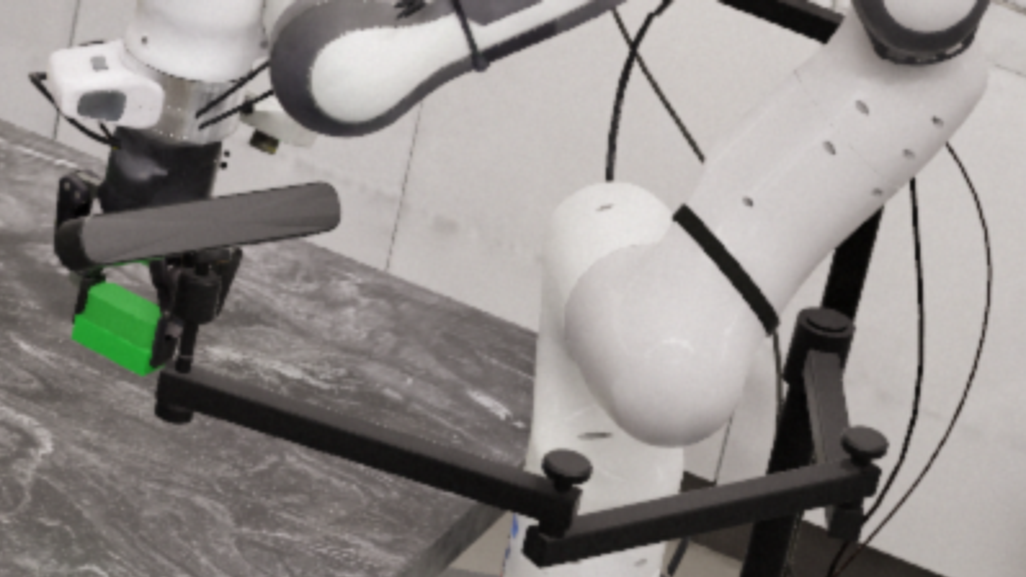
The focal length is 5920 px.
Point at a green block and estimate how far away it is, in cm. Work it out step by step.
Pixel: (109, 310)
Edge pixels: (108, 357), (139, 296)
Size in the image = sqrt((139 - 108)^2 + (357 - 296)^2) = 68 px
Actual size ≈ 4.8 cm
Distance = focal length * actual size / size in the image = 5920 * 4.8 / 68 = 417.9 cm
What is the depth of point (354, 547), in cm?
410.8
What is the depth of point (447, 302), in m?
4.445
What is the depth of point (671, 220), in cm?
414.1
